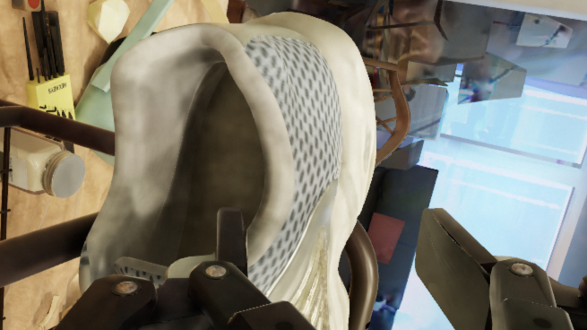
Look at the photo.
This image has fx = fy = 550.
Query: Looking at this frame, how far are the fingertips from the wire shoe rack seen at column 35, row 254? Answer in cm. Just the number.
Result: 9.8
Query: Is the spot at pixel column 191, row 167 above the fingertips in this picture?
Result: yes
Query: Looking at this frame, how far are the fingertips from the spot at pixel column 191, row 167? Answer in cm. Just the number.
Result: 9.6
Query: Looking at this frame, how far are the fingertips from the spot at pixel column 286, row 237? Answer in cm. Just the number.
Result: 2.0
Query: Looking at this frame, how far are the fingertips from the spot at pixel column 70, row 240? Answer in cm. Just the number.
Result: 9.4
